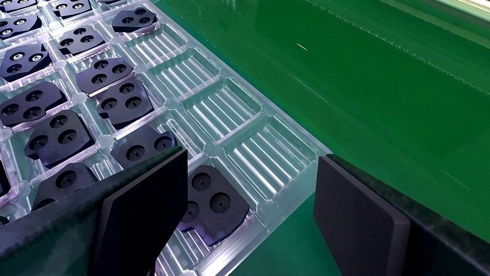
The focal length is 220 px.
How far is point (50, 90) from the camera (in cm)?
19.1
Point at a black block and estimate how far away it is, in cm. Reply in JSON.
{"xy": [130, 25], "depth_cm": 24.4}
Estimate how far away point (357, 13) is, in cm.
27.6
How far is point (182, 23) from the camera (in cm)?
26.3
